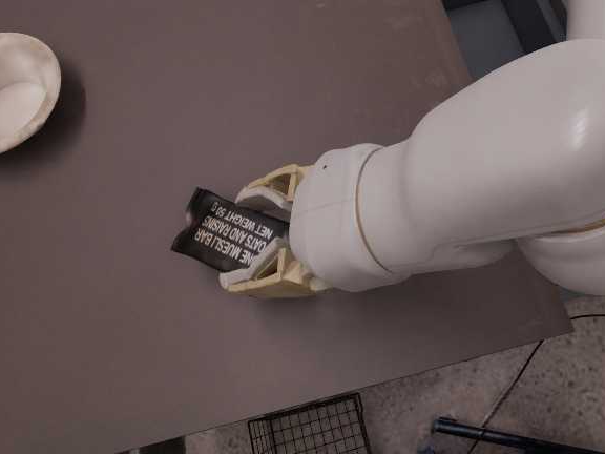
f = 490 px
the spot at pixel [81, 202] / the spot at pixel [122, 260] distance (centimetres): 8.2
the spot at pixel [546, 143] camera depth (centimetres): 18.1
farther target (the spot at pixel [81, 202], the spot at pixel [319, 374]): spot at pixel [81, 202]
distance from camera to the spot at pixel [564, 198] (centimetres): 18.8
